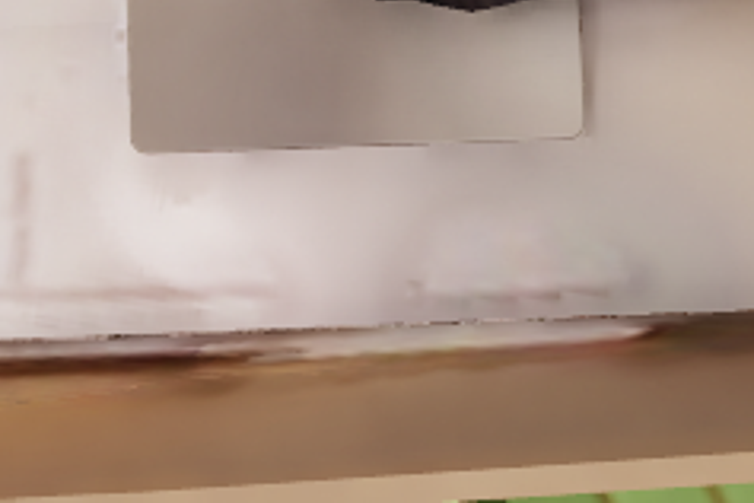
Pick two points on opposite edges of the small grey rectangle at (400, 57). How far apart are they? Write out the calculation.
True size ≈ 5.4 cm
Edges: (127, 67), (581, 51)
Size in pixels = √((581 - 127)² + (67 - 51)²) = 454 px
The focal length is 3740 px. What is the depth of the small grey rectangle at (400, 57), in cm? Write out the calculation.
Distance = focal length × true size / size in pixels = 3740 × 5.4 / 454 = 44.5 cm
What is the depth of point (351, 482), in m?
0.380
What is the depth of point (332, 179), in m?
0.443
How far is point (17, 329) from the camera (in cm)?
44.3
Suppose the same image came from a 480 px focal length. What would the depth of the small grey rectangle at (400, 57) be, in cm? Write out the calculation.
Distance = focal length × true size / size in pixels = 480 × 5.4 / 454 = 5.7 cm
